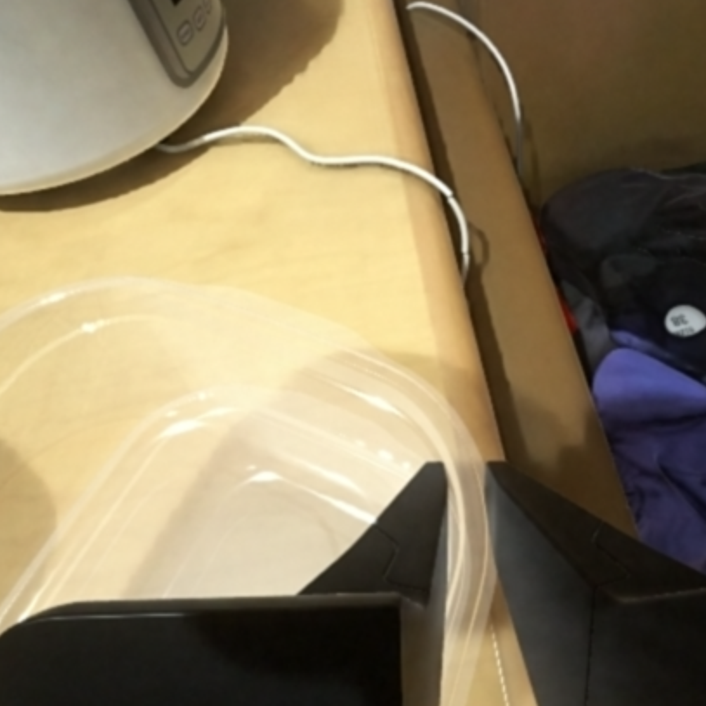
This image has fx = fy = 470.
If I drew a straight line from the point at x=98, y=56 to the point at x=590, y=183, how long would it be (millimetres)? Roughly 525 mm.
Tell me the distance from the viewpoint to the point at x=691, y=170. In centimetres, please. Estimated at 57.9 cm.
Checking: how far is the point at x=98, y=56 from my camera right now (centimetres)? It's 28.2 cm away.
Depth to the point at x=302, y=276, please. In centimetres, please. It's 30.1 cm away.
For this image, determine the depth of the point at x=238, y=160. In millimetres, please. Estimated at 356 mm.
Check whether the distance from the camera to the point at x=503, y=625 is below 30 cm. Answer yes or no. Yes
